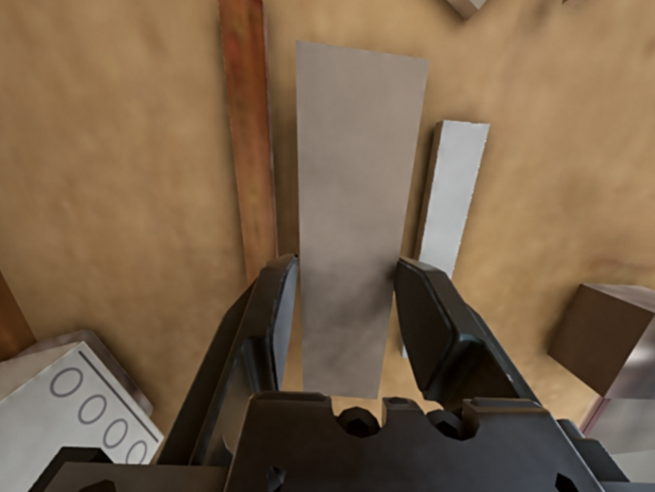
The camera sees the flat rectangular board near (361, 143) at a depth of 8.6 cm.
Of the pair point (487, 299) and the long grey bar near (453, 147), the one farther out is point (487, 299).
Depth comparison of point (219, 76) and point (80, 479): the farther is point (219, 76).
Point (613, 471) appears at a camera distance of 3.4 cm.
The distance from the long grey bar near (453, 147) to the flat rectangular board near (361, 143) is 5.0 cm.
The depth at the thin wooden strip near (251, 60) is 10.1 cm.
From the viewpoint of this photo, point (512, 134) is 11.8 cm away.
The distance from point (613, 471) to the thin wooden strip near (251, 60) is 14.2 cm.
